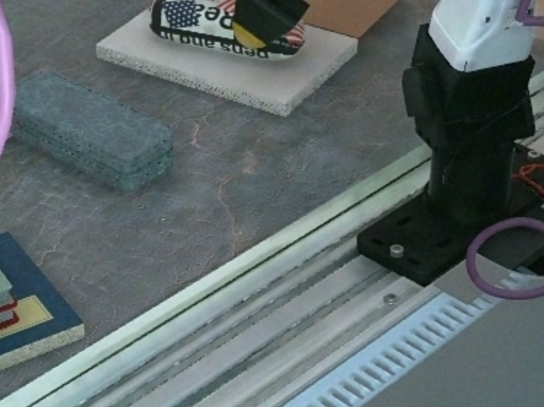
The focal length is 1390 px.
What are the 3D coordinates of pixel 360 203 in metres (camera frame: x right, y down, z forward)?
(0.073, 0.000, 1.156)

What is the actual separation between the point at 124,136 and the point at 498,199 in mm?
303

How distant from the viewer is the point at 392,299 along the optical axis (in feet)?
3.32

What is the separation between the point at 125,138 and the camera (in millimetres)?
1127

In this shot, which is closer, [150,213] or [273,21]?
[150,213]

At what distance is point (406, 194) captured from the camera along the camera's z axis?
116.8 cm

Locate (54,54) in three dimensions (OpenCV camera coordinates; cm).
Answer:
(-20.7, -14.2, 131.4)

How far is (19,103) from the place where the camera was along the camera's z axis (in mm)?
1171

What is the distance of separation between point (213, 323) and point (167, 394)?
111mm

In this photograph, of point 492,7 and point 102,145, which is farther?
point 102,145

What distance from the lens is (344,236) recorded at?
111.9 centimetres

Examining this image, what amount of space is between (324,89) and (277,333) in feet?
1.12

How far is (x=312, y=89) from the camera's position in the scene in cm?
125.8

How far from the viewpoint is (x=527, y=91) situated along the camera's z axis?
1062 mm

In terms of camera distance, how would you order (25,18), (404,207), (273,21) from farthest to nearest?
(25,18) > (273,21) > (404,207)

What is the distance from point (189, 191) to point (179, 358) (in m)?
0.20

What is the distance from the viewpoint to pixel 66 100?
1.18 metres
